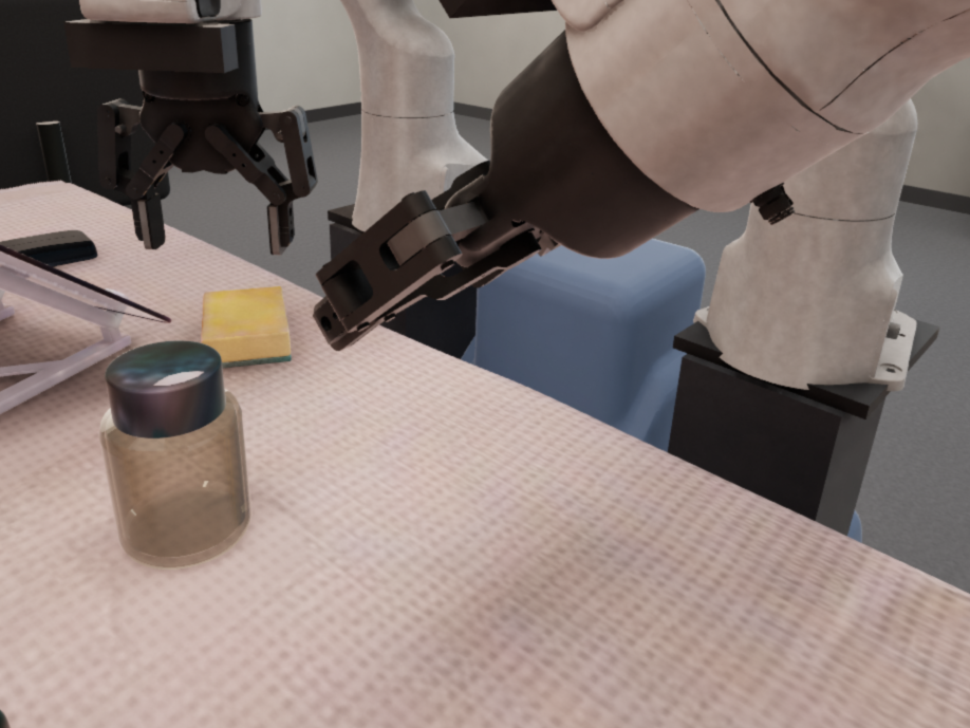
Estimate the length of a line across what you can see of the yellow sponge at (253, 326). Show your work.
Actual size: about 6.9 cm
Edges: (201, 331), (288, 324)
Size in the image = sqrt((288 - 201)^2 + (331 - 324)^2) = 87 px
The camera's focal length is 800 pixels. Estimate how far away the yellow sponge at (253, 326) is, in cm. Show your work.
Distance = focal length * actual size / size in the image = 800 * 6.9 / 87 = 63.4 cm
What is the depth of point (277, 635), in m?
0.41
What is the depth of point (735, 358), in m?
0.68
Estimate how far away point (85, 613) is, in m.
0.42
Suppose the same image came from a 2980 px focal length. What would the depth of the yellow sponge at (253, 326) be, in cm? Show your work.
Distance = focal length * actual size / size in the image = 2980 * 6.9 / 87 = 236.3 cm
